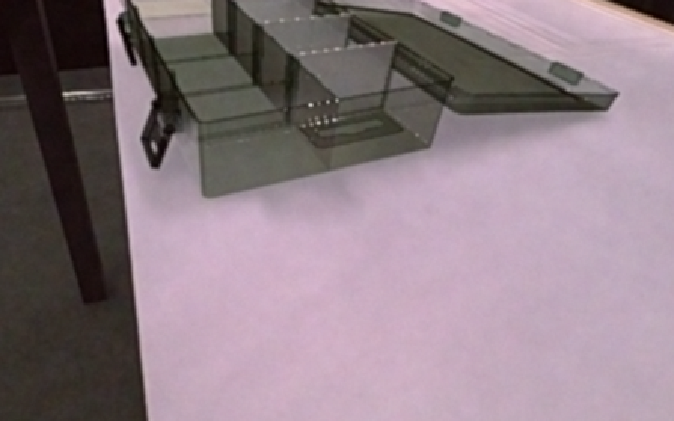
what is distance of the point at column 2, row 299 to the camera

The point at column 2, row 299 appears at a camera distance of 83.6 cm.

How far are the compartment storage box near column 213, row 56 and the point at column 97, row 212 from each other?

The point at column 97, row 212 lies at a distance from the compartment storage box near column 213, row 56 of about 88.9 cm.

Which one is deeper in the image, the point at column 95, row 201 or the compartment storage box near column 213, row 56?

Given the compartment storage box near column 213, row 56 and the point at column 95, row 201, the farther one from the lens is the point at column 95, row 201.

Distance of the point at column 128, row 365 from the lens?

The distance between the camera and the point at column 128, row 365 comes out to 79.3 cm.

